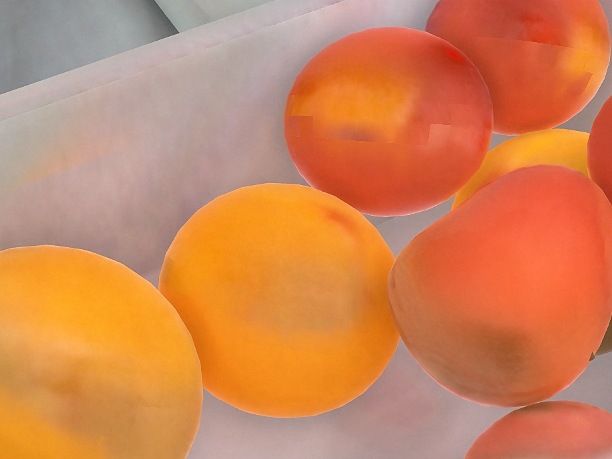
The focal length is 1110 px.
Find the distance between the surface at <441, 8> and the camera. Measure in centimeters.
34 centimeters
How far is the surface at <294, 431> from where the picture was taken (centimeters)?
32 centimeters
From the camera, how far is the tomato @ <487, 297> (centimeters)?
26 centimeters
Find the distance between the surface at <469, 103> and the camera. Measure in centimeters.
31 centimeters
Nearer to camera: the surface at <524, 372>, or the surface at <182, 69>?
the surface at <524, 372>
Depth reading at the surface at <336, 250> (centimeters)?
29 centimeters
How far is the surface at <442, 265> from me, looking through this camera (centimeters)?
26 centimeters
